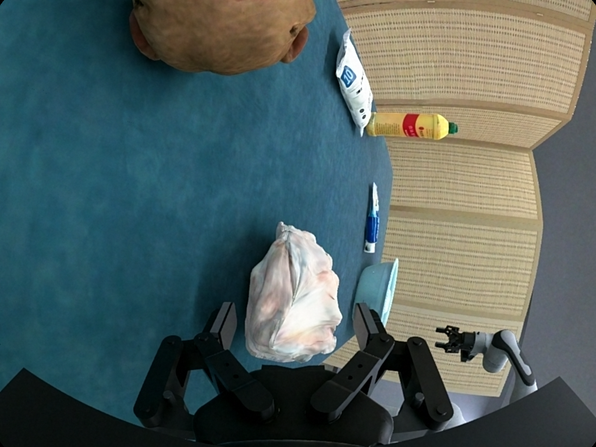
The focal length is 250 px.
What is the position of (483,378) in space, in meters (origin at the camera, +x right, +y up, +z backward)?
(1.123, -0.933, -1.045)

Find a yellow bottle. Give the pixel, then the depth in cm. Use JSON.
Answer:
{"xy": [400, 123], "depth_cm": 54.0}

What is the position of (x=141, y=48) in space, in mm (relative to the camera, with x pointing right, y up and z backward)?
(-84, 94, -96)

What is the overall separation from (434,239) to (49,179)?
4.988 ft

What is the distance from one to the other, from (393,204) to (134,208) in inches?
57.61

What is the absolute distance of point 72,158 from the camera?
0.302 feet

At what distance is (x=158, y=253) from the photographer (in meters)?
0.151

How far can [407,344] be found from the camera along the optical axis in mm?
119

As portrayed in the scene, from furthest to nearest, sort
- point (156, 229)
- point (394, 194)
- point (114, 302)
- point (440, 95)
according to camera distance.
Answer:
1. point (394, 194)
2. point (440, 95)
3. point (156, 229)
4. point (114, 302)

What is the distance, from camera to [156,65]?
124 mm

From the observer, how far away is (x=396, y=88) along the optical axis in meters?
1.004

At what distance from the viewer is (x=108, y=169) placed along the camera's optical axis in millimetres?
113

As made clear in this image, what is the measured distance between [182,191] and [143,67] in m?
0.090

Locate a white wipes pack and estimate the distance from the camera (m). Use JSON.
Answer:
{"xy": [358, 103], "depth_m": 0.418}

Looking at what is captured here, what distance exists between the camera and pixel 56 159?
0.084m

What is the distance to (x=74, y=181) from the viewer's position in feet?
0.312

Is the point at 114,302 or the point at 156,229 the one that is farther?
the point at 156,229

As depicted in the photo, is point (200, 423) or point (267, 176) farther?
point (267, 176)

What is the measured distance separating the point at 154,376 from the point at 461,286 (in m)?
1.534
